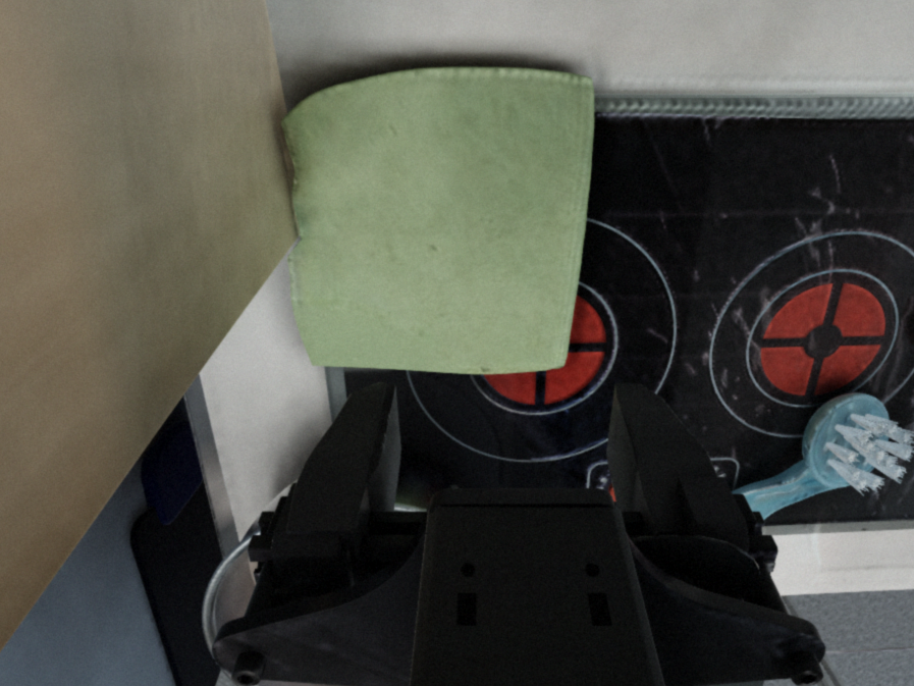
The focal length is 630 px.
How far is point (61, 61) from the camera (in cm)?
8.4
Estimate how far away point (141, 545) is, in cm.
34.3
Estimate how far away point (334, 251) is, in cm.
21.5
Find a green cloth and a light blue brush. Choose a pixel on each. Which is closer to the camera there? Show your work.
Green cloth: at (438, 177), depth ≈ 20.8 cm
Light blue brush: at (852, 421), depth ≈ 25.3 cm
Comparison: 20.8 < 25.3
Answer: green cloth
